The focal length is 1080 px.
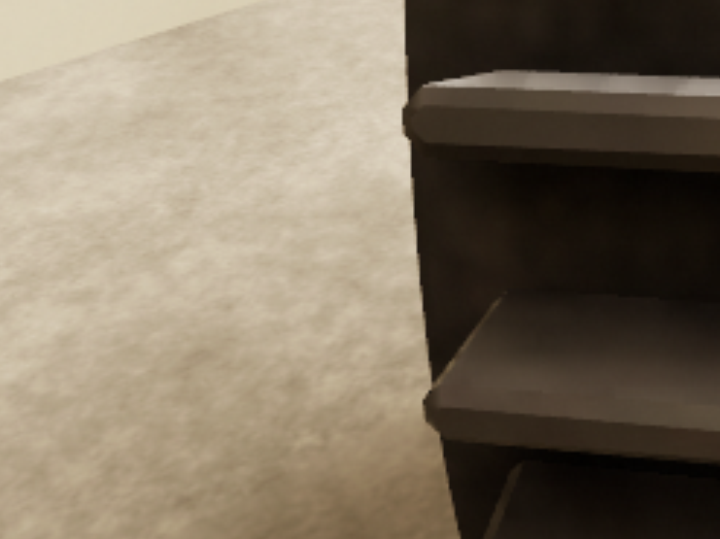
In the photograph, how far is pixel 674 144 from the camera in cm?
6.2

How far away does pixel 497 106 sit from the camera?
66 mm

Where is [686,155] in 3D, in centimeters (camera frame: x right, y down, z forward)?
(1.9, -0.7, 6.2)

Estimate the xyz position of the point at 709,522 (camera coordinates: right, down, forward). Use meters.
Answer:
(0.028, 0.021, 0.084)

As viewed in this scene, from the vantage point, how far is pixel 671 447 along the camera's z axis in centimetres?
6.8

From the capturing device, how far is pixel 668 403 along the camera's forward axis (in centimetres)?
6.8

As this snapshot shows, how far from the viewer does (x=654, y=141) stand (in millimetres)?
62

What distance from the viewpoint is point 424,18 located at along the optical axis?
0.085 metres

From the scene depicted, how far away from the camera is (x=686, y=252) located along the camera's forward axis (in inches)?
3.18

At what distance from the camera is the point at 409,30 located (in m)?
0.086

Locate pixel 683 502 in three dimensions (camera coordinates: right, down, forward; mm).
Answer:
(27, 20, 87)

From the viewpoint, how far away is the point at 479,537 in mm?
104
